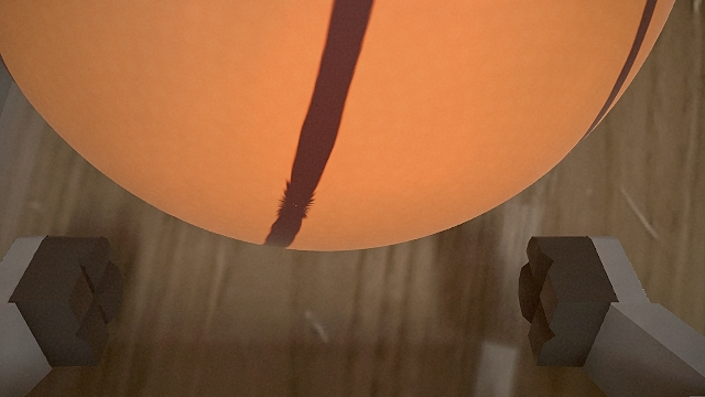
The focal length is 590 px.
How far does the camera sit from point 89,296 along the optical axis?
0.333ft

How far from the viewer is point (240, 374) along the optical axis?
14.8 cm

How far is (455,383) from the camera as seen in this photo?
14.8 cm

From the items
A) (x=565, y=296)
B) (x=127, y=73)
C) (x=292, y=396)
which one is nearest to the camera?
(x=127, y=73)

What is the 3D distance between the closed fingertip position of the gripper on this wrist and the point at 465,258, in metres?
0.053

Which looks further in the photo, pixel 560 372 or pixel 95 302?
pixel 560 372

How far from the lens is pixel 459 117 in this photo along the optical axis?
0.066 meters

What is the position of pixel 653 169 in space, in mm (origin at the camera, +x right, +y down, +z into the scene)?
(80, -8, 157)

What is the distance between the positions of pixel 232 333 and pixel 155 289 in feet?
0.075

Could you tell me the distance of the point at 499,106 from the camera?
67 millimetres

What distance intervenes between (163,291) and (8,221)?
0.045 m

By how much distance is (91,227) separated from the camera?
15.4 cm

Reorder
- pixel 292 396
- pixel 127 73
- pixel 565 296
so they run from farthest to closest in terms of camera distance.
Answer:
pixel 292 396
pixel 565 296
pixel 127 73

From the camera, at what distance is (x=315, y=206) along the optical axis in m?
0.076

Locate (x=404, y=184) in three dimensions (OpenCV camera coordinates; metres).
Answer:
(0.006, -0.002, 0.073)

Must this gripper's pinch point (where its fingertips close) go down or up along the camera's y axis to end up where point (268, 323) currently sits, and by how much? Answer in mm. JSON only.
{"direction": "down", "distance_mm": 21}

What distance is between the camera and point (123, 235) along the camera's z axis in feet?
0.505

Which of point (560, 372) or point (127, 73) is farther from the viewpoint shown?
point (560, 372)

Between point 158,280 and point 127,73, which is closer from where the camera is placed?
point 127,73

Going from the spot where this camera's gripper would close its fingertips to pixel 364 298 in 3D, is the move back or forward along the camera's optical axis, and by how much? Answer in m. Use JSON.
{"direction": "forward", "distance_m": 0.037}

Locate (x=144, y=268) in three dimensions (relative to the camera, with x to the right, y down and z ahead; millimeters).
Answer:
(-53, 18, 153)

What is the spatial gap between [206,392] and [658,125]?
0.136 meters

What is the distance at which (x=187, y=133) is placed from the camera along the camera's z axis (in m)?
0.067

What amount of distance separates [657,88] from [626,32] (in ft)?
0.337

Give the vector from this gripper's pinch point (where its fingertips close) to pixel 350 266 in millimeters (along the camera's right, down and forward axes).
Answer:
(6, 7, 39)
